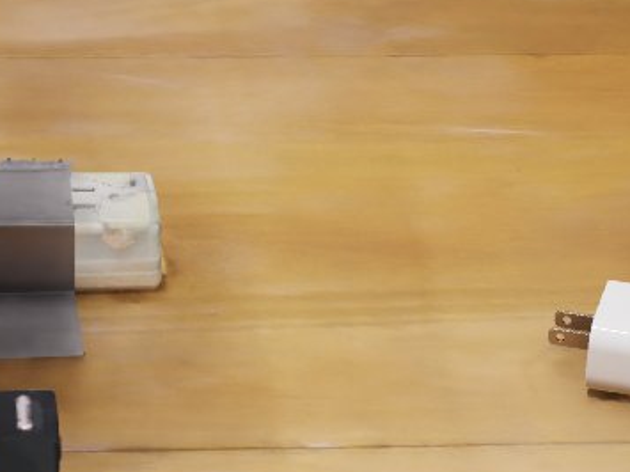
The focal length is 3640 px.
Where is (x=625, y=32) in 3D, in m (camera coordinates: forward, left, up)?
(1.512, -0.128, 0.084)

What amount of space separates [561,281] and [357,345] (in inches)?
3.58

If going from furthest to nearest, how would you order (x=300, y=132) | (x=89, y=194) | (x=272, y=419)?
(x=300, y=132) > (x=89, y=194) > (x=272, y=419)

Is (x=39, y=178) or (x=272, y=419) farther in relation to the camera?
(x=39, y=178)

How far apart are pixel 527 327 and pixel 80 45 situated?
0.28 meters

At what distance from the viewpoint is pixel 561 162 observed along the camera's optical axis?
140.4 cm

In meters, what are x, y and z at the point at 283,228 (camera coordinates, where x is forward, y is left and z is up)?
(1.347, 0.012, 0.003)

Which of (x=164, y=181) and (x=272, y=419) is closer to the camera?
(x=272, y=419)

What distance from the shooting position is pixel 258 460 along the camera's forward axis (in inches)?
47.26

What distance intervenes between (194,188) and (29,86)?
10.7 centimetres

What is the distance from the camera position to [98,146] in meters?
1.40

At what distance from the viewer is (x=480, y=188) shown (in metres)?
1.38

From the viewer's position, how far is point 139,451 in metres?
1.20

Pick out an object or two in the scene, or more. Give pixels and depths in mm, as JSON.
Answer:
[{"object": "white power strip", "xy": [128, 252], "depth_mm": 1288}, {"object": "duct tape", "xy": [22, 222], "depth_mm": 1279}]

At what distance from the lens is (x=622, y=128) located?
4.700 ft

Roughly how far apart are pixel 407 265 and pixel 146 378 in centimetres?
12.8

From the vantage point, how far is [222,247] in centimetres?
133.1

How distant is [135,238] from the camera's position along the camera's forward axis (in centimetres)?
128.6
